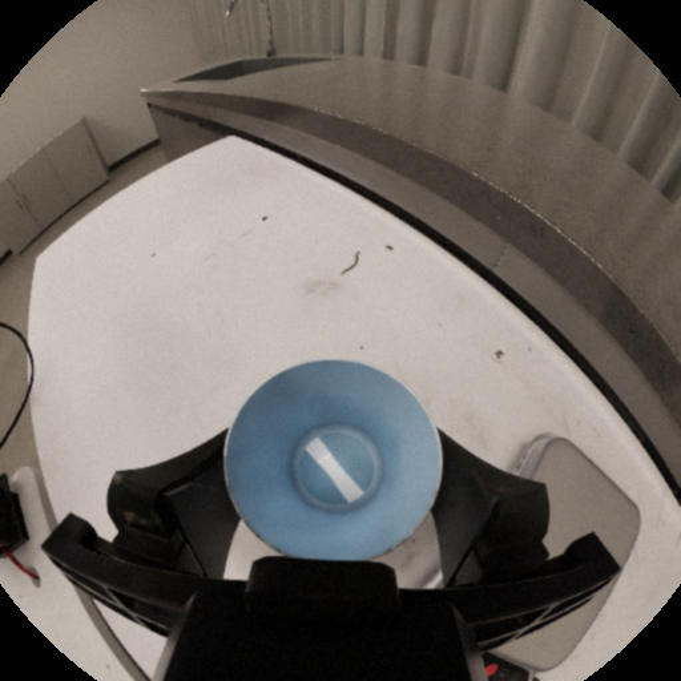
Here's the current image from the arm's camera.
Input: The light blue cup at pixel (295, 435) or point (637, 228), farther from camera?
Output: Point (637, 228)
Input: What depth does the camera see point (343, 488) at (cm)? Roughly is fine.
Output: ~15 centimetres
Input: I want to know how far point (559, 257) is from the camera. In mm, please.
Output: ~169 millimetres
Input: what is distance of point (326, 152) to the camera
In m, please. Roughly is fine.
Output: ~0.33 metres
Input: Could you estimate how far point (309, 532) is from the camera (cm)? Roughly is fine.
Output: ~10 centimetres
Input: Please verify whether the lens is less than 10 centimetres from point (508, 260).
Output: No
